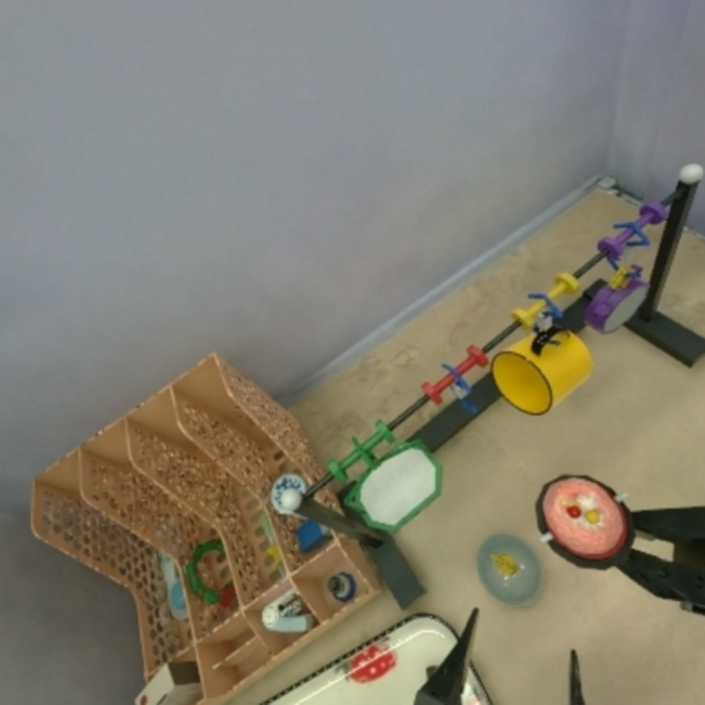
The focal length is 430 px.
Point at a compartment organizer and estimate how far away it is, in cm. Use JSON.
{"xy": [152, 423], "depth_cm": 66.5}
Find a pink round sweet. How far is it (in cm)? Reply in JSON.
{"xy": [580, 512], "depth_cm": 33.1}
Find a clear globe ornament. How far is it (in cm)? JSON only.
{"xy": [516, 560], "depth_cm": 52.7}
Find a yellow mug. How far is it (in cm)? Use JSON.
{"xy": [531, 385], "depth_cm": 59.3}
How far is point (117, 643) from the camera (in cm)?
64.1
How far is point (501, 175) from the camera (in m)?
0.78
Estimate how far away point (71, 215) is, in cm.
49.8
